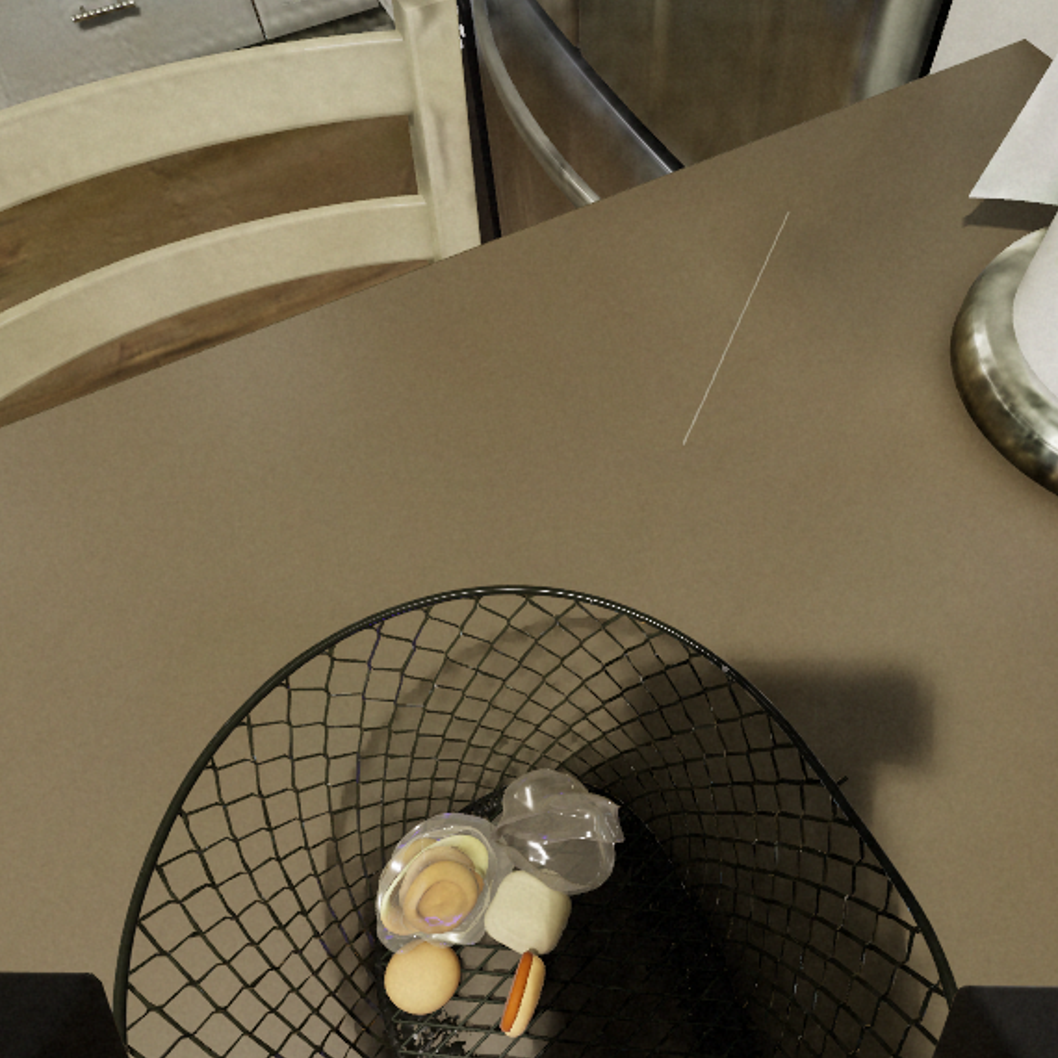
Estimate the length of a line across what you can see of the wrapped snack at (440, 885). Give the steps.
True span ≈ 4.9 cm
Opposite edges: (411, 950), (473, 815)
Apparent span = √((473 - 411)² + (950 - 815)²) = 149 px
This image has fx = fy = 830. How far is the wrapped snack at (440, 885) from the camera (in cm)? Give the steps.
Depth = focal length · true span / apparent span = 830 · 4.9 / 149 = 27.3 cm
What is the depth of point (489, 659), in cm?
33.5
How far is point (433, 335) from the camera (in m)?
0.416
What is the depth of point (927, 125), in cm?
47.7
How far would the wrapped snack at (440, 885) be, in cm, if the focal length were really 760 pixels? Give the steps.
Depth = focal length · true span / apparent span = 760 · 4.9 / 149 = 25.0 cm
